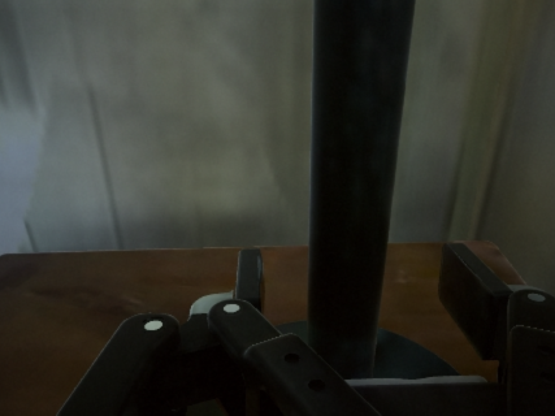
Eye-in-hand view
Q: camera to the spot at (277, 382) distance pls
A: around 87 millimetres
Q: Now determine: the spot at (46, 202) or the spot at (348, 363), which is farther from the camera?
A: the spot at (46, 202)
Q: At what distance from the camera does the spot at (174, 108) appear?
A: around 442 millimetres
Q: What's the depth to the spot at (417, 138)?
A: around 500 millimetres
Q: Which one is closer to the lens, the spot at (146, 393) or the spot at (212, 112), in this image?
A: the spot at (146, 393)
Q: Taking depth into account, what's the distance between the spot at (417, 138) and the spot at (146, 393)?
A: around 440 millimetres
